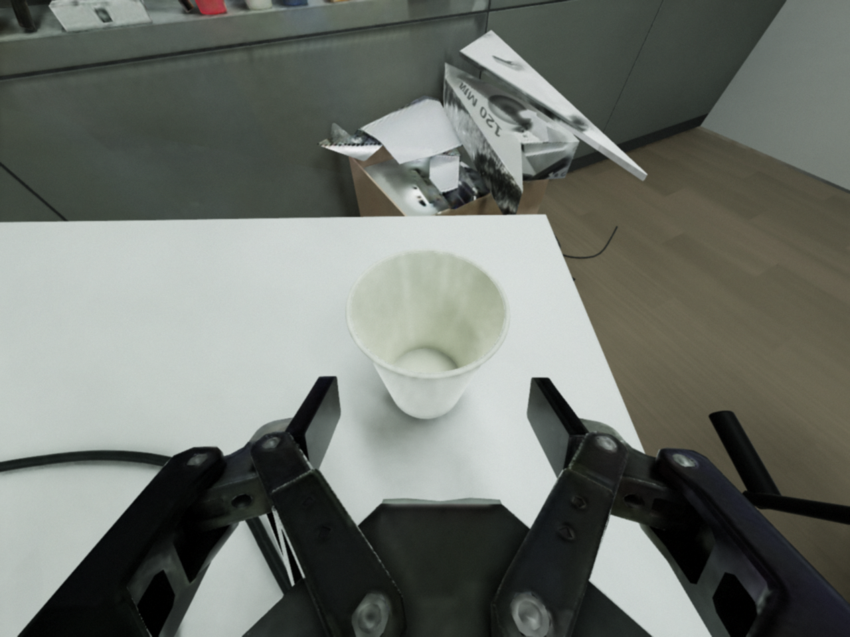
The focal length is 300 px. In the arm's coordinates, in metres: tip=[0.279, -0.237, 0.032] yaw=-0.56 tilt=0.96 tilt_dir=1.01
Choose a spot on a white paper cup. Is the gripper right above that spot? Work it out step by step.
White paper cup: at (396, 308)
Spot straight below the gripper: (429, 433)
Gap right in the image ≈ -0.025 m
Gap up in the image ≈ 0.070 m
Image right, in the arm's axes = (cos(yaw), sin(yaw)) = (cos(-0.56), sin(-0.56)) = (0.847, -0.531)
Image up, in the arm's axes = (-sin(yaw), cos(yaw)) = (0.531, 0.847)
Move = gap right × image right + gap up × image up = -0.025 × (0.847, -0.531) + 0.070 × (0.531, 0.847) = (0.016, 0.073) m
New position = tip + move = (0.279, -0.237) + (0.016, 0.073) = (0.295, -0.164) m
Distance to move = √(0.016² + 0.073²) = 0.075 m
Lined up (within 0.02 m)? 0.075 ≥ 0.02, so no
